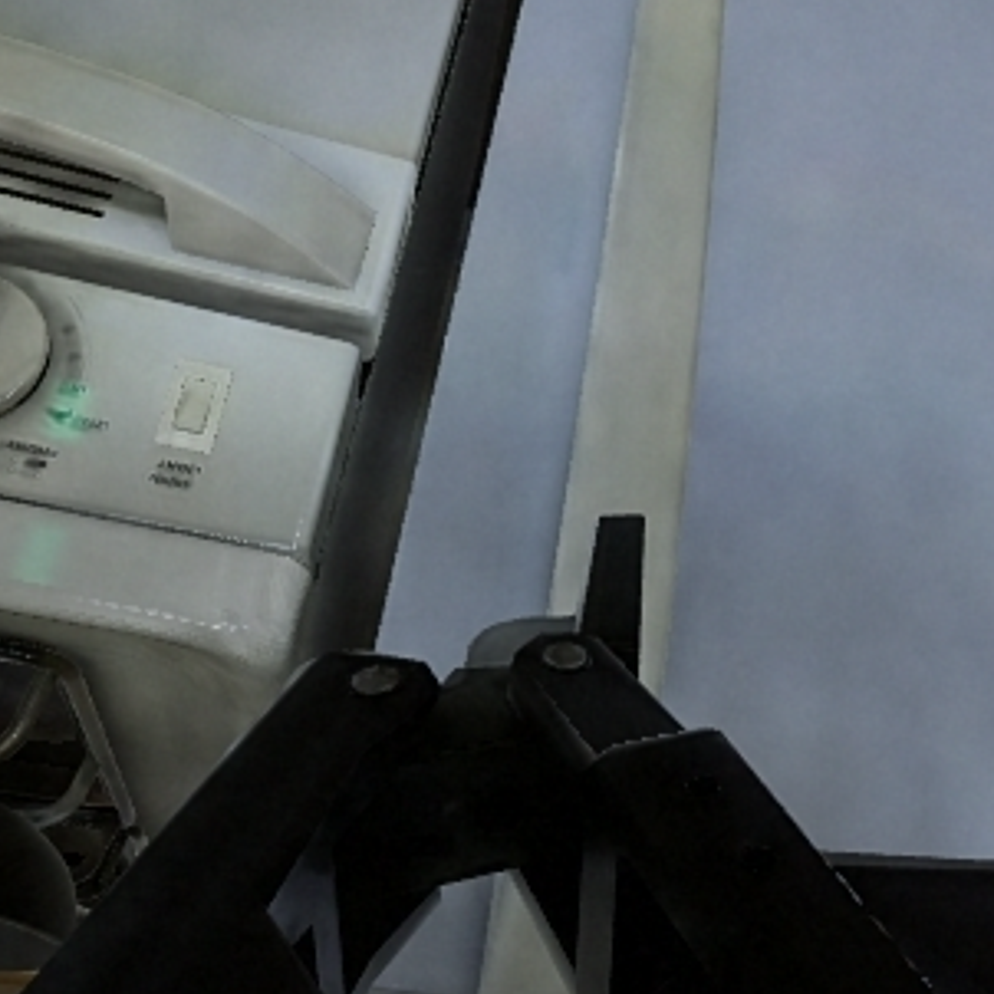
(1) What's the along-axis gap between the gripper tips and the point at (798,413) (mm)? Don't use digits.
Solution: One hundred ninety-two millimetres
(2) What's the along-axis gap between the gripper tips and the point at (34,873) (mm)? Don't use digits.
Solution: One hundred eighty millimetres
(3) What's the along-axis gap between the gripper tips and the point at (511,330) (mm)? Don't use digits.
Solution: One hundred eighty-seven millimetres
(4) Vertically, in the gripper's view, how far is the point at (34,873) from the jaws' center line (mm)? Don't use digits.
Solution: Down: two hundred five millimetres
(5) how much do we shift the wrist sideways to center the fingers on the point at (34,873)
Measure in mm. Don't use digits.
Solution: Left: two hundred forty-six millimetres
